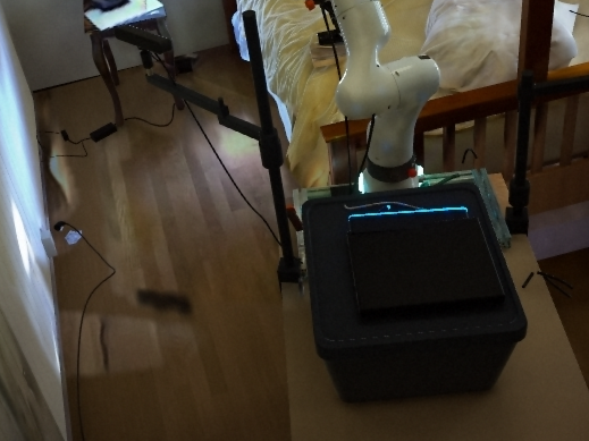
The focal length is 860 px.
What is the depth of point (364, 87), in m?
1.933
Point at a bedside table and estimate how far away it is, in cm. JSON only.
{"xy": [136, 6], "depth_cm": 393.3}
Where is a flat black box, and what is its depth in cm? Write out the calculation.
Location: (435, 261)
Edges: (351, 264), (489, 249)
Apparent size = √((489 − 351)² + (264 − 249)²) = 139 px
Real size ≈ 27.3 cm
Depth = focal length × real size / apparent size = 860 × 27.3 / 139 = 168.9 cm
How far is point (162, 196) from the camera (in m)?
3.658
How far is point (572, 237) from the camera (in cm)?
297.9
